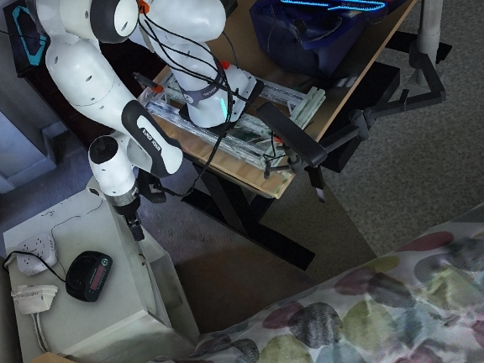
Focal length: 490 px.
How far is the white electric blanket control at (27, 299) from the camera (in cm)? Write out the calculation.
True size ≈ 10.7 cm
Edge pixels: (13, 299), (52, 299)
Size in the image = 52 - 13 = 39 px
Distance from the camera = focal length · true size / size in the image = 490 · 10.7 / 39 = 134.4 cm
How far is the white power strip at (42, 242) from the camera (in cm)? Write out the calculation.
True size ≈ 7.1 cm
Edge pixels: (36, 255), (47, 233)
Size in the image = √((47 - 36)² + (255 - 233)²) = 25 px
Distance from the camera = focal length · true size / size in the image = 490 · 7.1 / 25 = 139.2 cm
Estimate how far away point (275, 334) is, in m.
1.383
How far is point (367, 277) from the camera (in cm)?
142.4
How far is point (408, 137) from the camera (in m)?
2.035
